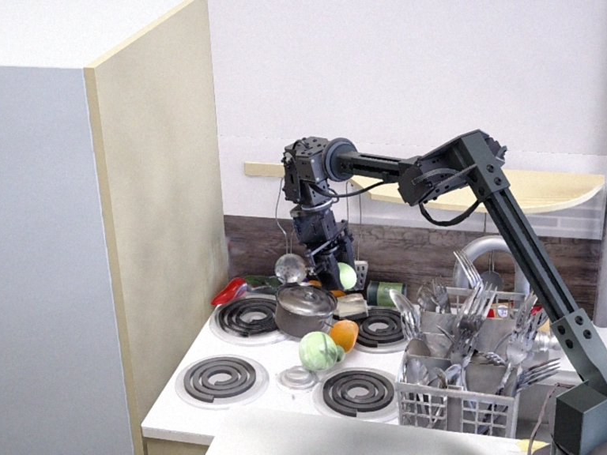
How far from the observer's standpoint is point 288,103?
1.452m

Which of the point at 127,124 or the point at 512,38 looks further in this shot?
the point at 512,38

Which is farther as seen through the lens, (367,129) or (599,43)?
(367,129)

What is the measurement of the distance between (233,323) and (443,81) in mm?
465

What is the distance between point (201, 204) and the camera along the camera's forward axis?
145.3 cm

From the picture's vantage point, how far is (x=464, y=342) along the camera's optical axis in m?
1.128

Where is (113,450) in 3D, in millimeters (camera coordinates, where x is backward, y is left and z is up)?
(-1315, 250, -294)

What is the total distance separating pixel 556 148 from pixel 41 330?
2.395 feet

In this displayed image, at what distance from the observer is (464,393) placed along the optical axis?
113.0cm

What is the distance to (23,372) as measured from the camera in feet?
4.250

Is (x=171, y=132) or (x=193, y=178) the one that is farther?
(x=193, y=178)

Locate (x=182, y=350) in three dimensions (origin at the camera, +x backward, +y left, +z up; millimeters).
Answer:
(-1422, 171, -175)

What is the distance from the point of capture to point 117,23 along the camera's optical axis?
1.260m

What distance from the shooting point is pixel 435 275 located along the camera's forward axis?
59.56 inches

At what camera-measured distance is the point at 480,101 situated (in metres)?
1.382

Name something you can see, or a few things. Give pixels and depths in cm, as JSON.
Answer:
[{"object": "pale green toy vegetable", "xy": [311, 347], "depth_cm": 135.8}, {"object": "metal pot", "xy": [316, 324], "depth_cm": 144.1}, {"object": "silver fork", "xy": [519, 378], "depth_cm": 111.0}, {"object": "silver skimmer ladle", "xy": [293, 265], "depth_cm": 153.6}, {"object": "silver cutlery", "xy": [466, 322], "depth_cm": 120.9}]

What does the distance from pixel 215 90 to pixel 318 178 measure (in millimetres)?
405

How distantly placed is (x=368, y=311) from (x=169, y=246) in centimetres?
33.8
